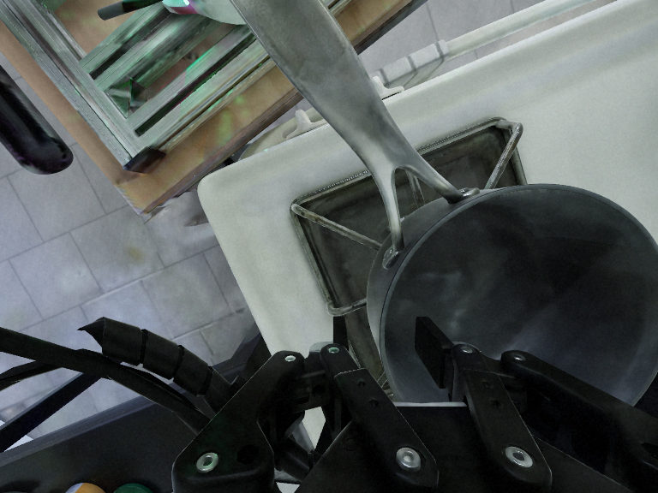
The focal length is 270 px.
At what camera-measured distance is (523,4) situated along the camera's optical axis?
3.459 ft

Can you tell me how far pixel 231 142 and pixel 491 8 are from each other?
128.7 cm

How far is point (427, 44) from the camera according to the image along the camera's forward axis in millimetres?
1072

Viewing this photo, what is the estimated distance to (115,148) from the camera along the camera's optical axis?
12.64 inches

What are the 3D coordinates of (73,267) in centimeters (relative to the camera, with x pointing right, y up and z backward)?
(-111.4, -9.1, -119.1)

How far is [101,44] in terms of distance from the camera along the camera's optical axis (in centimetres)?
30.4

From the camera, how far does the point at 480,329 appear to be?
0.793 ft

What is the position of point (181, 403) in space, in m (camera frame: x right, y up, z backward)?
(-0.056, -0.060, -0.104)

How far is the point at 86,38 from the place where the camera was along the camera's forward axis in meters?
0.339

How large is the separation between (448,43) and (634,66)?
0.199 meters

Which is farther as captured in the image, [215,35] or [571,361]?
[215,35]

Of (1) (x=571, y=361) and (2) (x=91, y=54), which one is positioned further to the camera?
(2) (x=91, y=54)

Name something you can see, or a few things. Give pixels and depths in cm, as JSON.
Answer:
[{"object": "oven door handle", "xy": [496, 32], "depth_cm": 36.6}, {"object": "grate", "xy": [361, 304], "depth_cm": 24.1}]

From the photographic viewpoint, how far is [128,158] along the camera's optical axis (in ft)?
1.058

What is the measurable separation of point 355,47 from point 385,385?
0.418 metres

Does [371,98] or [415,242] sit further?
[415,242]

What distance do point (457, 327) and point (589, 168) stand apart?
201 mm

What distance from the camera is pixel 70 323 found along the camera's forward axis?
4.029 ft
